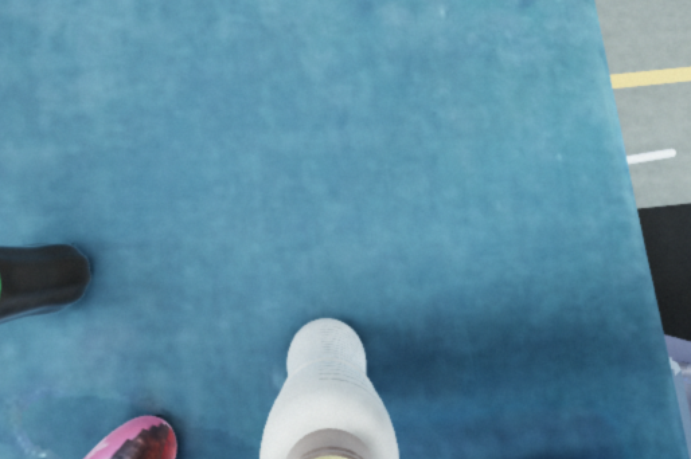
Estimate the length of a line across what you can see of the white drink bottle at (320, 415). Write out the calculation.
Physical size ≈ 5.7 cm
Opposite edges: (267, 418), (387, 412)
Size in pixels = sqrt((387 - 267)^2 + (418 - 412)^2) = 120 px
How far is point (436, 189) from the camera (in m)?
0.369
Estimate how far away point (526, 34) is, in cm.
38.6
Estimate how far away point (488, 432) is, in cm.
34.6
